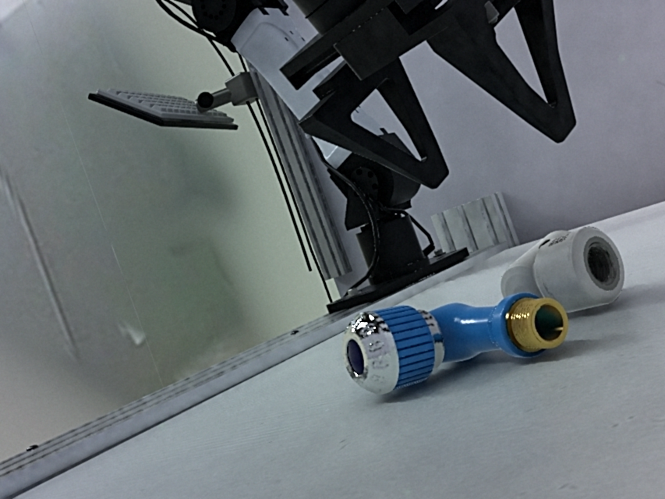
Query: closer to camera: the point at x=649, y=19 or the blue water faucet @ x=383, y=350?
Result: blue water faucet @ x=383, y=350
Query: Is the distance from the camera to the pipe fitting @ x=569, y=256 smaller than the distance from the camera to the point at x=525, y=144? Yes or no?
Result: Yes
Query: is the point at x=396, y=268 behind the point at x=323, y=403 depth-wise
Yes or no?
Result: Yes
